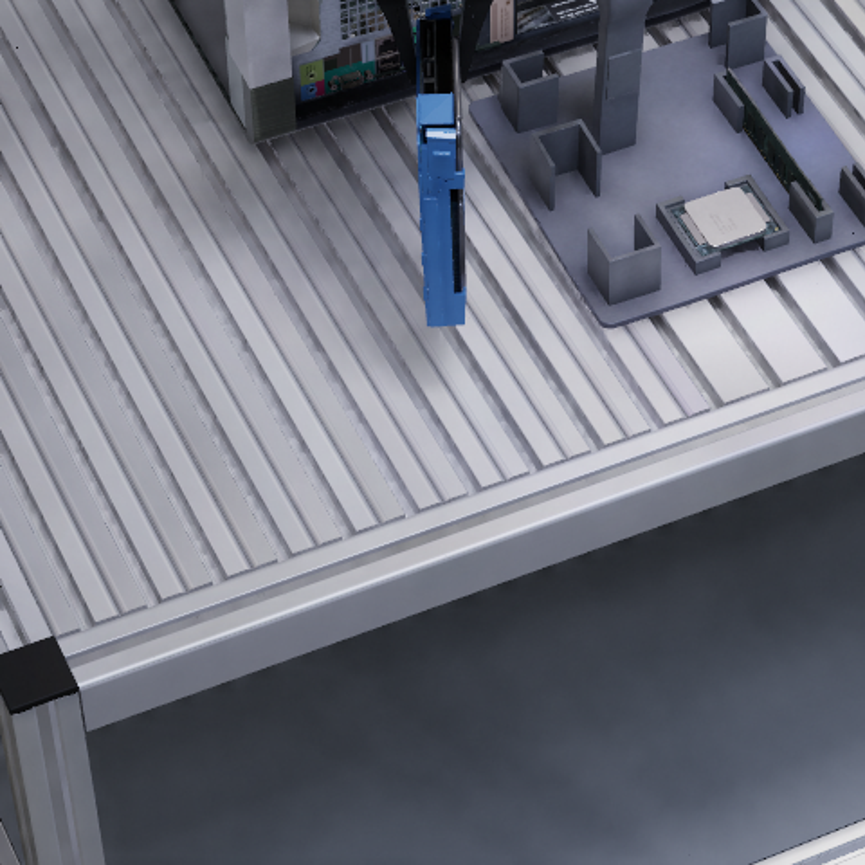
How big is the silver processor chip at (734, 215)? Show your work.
Real size ≈ 5.3 cm
Edges: (686, 233), (762, 206)
Size in the image = sqrt((762 - 686)^2 + (233 - 206)^2) = 81 px
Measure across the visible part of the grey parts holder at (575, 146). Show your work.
Real size ≈ 18.4 cm
Edges: (598, 31), (754, 281)
Size in the image = sqrt((754 - 598)^2 + (281 - 31)^2) = 295 px
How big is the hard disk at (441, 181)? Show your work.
Real size ≈ 18.5 cm
Edges: (435, 7), (446, 325)
Size in the image = sqrt((446 - 435)^2 + (325 - 7)^2) = 318 px
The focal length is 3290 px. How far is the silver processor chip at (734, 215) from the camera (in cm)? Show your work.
Depth = focal length * real size / size in the image = 3290 * 5.3 / 81 = 215.3 cm
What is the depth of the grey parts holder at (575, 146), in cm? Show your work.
Depth = focal length * real size / size in the image = 3290 * 18.4 / 295 = 205.2 cm
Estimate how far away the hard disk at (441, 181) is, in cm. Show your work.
Depth = focal length * real size / size in the image = 3290 * 18.5 / 318 = 191.4 cm
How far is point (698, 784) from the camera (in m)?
2.415
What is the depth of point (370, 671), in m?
2.482
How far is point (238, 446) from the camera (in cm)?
194.8
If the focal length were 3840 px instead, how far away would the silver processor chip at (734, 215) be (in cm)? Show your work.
Depth = focal length * real size / size in the image = 3840 * 5.3 / 81 = 251.3 cm
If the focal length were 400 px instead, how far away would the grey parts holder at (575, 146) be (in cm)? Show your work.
Depth = focal length * real size / size in the image = 400 * 18.4 / 295 = 24.9 cm
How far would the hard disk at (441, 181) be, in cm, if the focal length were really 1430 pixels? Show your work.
Depth = focal length * real size / size in the image = 1430 * 18.5 / 318 = 83.2 cm
